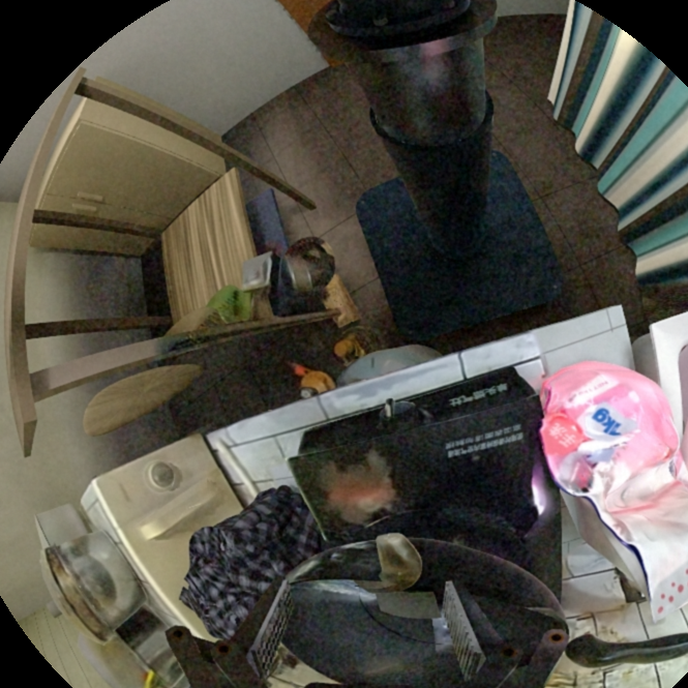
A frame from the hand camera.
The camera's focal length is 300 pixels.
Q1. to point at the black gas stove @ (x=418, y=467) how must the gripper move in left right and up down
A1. Right 0.050 metres and up 0.031 metres.

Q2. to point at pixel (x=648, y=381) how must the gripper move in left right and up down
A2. Right 0.270 metres and up 0.115 metres.

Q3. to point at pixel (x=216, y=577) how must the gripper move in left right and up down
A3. Left 0.184 metres and down 0.117 metres.

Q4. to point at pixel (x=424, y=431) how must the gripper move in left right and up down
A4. Right 0.054 metres and up 0.069 metres.

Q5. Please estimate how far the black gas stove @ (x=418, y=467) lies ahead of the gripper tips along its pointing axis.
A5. Approximately 0.158 metres.

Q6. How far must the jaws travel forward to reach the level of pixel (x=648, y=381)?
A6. Approximately 0.059 metres.

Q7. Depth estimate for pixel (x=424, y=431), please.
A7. Approximately 0.287 metres.

